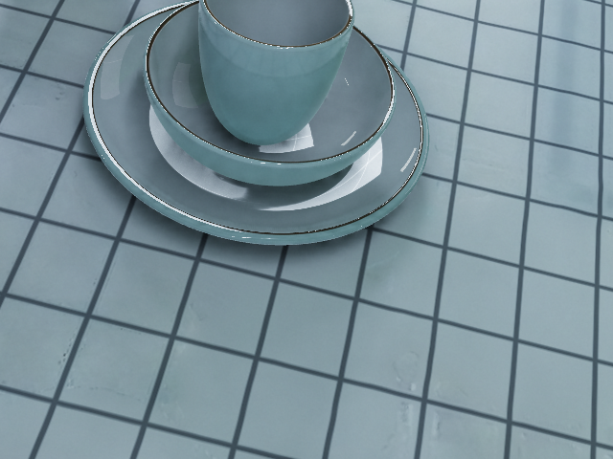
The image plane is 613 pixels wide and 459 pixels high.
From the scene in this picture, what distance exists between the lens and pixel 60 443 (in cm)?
49.0

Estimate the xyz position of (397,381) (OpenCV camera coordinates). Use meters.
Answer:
(0.041, 0.070, 0.540)

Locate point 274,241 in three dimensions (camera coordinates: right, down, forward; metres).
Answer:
(-0.015, 0.006, 0.555)

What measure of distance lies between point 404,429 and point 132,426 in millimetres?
120

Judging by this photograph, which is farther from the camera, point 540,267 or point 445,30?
point 445,30

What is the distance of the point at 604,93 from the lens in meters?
0.697

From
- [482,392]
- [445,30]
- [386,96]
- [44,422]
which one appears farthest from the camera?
[445,30]

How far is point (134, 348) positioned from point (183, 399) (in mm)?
34

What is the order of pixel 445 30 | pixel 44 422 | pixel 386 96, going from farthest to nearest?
1. pixel 445 30
2. pixel 386 96
3. pixel 44 422

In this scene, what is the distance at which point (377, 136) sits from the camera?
1.859 ft

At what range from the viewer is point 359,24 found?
0.702 meters

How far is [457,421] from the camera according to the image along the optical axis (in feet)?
1.745

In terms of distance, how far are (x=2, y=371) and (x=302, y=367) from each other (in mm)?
132

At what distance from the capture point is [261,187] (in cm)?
59.3

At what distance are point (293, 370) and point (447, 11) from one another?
11.44 inches

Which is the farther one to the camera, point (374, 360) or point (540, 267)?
point (540, 267)

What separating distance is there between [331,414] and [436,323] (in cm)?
7.6

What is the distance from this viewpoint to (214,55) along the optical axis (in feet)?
1.801

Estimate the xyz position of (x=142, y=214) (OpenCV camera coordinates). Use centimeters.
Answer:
(-8.1, -0.7, 57.8)

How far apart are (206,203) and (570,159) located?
0.212 m

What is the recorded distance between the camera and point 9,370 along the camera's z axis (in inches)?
20.00

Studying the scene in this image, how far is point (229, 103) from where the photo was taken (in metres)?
0.563

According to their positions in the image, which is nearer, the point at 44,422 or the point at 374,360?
the point at 44,422
